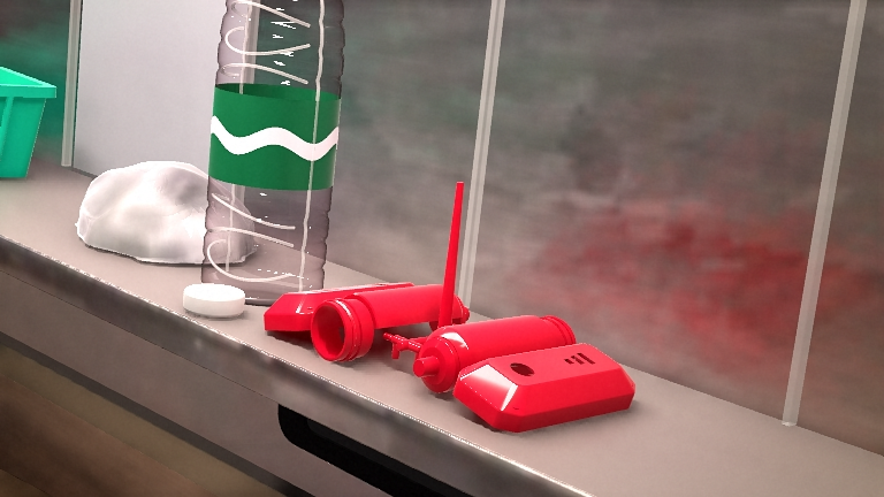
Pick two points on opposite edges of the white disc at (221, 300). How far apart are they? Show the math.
Actual size ≈ 3.2 cm
Endpoints: (183, 300), (245, 300)
Apparent size = 245 − 183 = 62 px
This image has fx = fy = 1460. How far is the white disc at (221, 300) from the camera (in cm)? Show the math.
Depth = focal length × actual size / apparent size = 1460 × 3.2 / 62 = 75.4 cm
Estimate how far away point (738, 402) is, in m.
0.702
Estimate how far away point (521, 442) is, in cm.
61.4
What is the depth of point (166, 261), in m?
0.863
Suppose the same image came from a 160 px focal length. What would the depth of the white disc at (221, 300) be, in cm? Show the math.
Depth = focal length × actual size / apparent size = 160 × 3.2 / 62 = 8.3 cm
